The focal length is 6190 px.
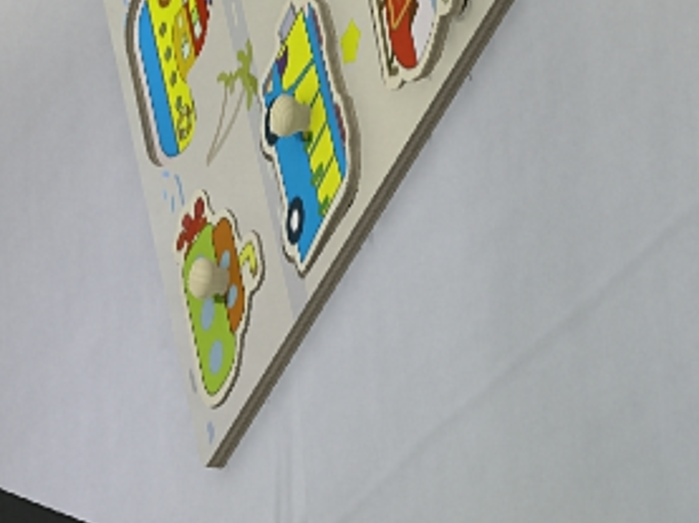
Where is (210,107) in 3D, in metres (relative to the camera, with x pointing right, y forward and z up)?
(-0.042, 1.887, 0.047)

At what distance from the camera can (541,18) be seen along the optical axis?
1700 mm

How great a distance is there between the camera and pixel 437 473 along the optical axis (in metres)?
1.722

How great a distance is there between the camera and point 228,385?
1.845m

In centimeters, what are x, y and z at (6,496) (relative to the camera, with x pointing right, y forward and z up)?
(-9.5, 170.4, -6.5)

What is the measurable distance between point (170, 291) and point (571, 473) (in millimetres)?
278

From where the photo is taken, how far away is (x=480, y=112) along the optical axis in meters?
1.727

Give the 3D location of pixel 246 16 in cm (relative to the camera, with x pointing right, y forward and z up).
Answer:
(-3.1, 187.1, 7.4)

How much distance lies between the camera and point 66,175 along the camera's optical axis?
6.568 ft

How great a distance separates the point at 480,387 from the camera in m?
1.704

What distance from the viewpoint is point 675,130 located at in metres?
1.619

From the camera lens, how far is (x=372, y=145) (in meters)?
1.776

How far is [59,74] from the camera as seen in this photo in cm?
202.0
